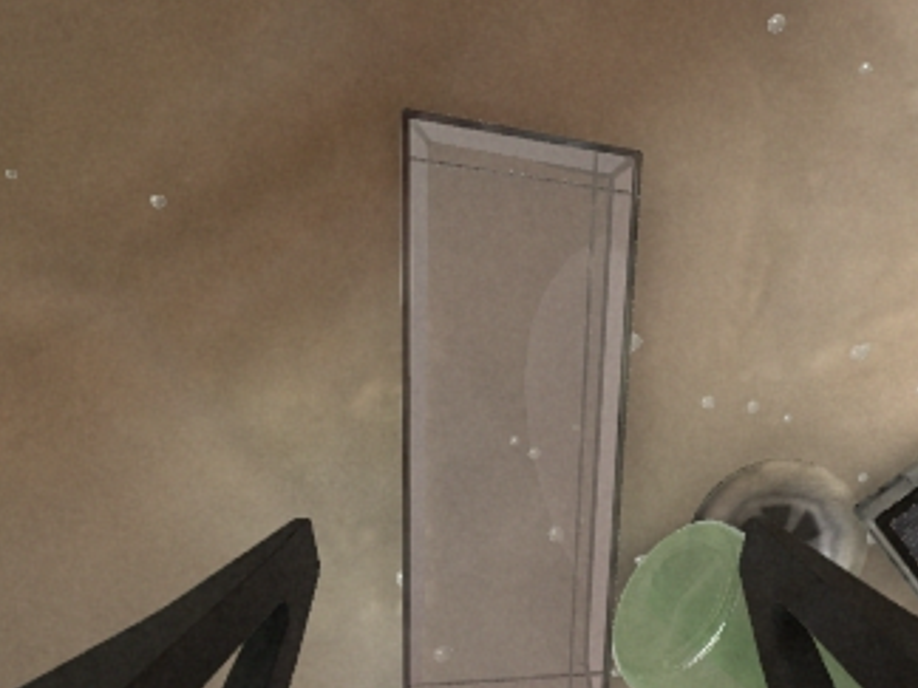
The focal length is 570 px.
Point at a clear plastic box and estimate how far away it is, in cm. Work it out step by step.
Position in the image: (477, 672)
Edge pixels: (402, 444), (622, 444)
Span in pixels = 622 − 402 = 220 px
Physical span ≈ 6.1 cm
Distance = focal length × physical span ÷ span in pixels = 570 × 6.1 ÷ 220 = 15.8 cm
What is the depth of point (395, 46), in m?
0.168
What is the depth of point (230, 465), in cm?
18.2
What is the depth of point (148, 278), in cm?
17.4
